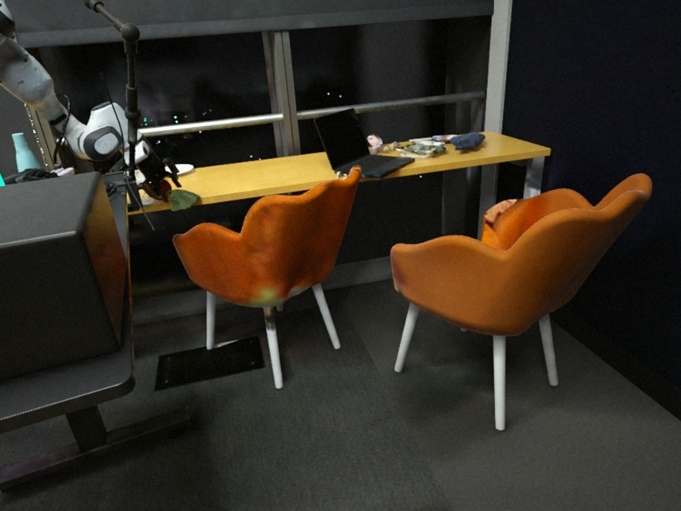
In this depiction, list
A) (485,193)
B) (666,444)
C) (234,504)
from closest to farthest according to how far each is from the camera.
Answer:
(234,504)
(666,444)
(485,193)

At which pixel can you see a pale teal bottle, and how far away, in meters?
(22, 151), 1.474 meters

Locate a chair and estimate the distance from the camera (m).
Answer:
(447, 280), 1.367 m

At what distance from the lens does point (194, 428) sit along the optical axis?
1633mm

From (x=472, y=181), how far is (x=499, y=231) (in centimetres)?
83.5

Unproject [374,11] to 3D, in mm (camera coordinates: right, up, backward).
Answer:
(146, 1043, -1988)

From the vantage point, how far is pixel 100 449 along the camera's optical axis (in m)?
1.46

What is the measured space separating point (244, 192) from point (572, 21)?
1.34 metres

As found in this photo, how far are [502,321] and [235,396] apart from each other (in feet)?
3.37

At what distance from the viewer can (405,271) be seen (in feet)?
4.87

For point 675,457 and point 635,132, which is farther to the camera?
point 635,132

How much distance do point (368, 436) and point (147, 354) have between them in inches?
42.96

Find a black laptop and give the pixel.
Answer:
[353, 151]

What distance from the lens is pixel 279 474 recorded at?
143.7cm

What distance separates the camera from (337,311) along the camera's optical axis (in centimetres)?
227.9

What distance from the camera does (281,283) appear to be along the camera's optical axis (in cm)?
160.0

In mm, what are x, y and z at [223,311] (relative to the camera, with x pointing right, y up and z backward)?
(-593, -286, -2345)

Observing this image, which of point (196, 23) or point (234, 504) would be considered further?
point (196, 23)

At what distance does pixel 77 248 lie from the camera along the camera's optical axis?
1.504ft

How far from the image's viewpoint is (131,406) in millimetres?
1756

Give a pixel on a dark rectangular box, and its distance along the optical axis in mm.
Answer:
[57, 264], 457 mm
